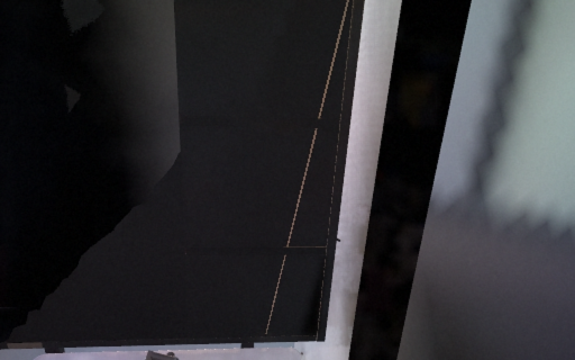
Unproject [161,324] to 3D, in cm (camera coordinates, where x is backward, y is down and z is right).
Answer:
(-84.0, 25.2, -22.0)

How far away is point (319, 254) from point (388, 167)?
62.9 centimetres

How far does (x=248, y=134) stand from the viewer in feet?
2.300

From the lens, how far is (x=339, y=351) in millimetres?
993

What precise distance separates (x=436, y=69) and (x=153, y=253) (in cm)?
87.1

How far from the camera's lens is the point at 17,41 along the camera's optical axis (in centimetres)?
70.2

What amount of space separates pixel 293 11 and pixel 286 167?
22.3 centimetres

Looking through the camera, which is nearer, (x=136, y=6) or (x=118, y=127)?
(x=136, y=6)

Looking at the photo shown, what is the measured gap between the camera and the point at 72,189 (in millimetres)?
811

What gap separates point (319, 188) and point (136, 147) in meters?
0.307

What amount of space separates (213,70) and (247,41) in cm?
6.1

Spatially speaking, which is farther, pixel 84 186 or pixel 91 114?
pixel 84 186

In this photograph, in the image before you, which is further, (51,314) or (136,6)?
(51,314)

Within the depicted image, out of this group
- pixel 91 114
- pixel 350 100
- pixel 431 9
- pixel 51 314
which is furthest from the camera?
pixel 431 9

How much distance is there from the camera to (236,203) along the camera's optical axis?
748 millimetres

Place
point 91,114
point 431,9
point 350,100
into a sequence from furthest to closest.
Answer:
point 431,9
point 91,114
point 350,100

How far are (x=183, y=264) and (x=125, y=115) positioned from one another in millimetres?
258

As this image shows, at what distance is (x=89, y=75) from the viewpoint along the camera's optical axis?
0.732 metres

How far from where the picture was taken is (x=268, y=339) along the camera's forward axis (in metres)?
0.877

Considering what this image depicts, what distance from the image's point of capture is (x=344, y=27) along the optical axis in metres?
0.647

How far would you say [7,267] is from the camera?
0.866m

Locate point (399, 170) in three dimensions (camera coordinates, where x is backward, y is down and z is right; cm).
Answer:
(-137.5, -2.7, 31.9)

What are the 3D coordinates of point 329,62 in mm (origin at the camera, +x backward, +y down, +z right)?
(-666, -162, 58)
